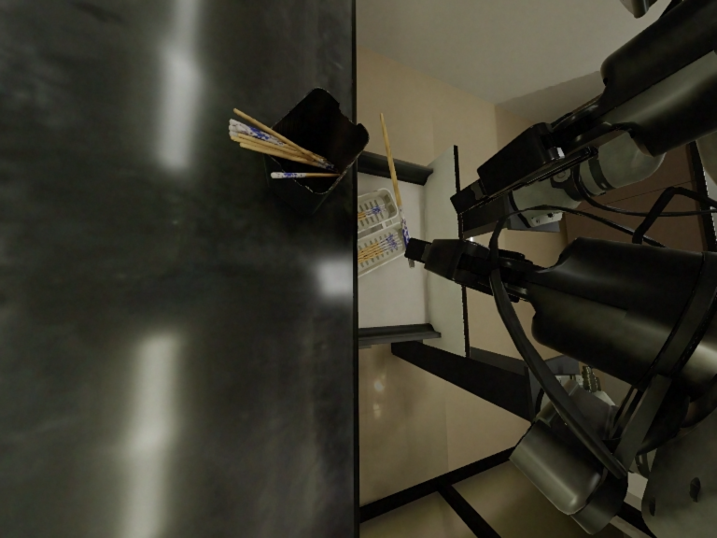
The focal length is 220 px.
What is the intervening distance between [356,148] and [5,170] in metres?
0.48

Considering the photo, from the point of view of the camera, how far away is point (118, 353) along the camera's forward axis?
31.4cm

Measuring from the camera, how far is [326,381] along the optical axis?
1.366 ft

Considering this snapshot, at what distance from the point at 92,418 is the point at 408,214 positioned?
80.1 centimetres

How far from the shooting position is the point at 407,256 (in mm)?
239

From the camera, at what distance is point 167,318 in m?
0.34

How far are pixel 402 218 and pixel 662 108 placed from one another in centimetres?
18.1

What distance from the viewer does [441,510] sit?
4.613 ft

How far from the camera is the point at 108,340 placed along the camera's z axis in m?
0.31

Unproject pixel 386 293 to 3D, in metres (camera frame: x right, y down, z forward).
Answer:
(0.086, 0.078, 0.697)

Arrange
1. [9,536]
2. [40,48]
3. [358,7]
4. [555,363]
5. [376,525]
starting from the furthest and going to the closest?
1. [358,7]
2. [376,525]
3. [555,363]
4. [40,48]
5. [9,536]

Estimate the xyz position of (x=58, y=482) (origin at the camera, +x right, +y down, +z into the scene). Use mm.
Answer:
(-379, 269, 281)

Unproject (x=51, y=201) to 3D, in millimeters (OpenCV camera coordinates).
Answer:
(-420, -93, 305)

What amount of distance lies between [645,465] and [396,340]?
1.711 ft

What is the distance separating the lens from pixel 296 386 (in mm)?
396

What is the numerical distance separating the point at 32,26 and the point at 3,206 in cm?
26.5

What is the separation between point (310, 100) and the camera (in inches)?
13.63

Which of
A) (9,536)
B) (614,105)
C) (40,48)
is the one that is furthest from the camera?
(40,48)

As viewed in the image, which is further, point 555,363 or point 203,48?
point 555,363

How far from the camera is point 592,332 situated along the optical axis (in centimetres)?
11.3

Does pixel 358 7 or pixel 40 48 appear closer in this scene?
pixel 40 48

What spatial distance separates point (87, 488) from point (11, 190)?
0.40 meters
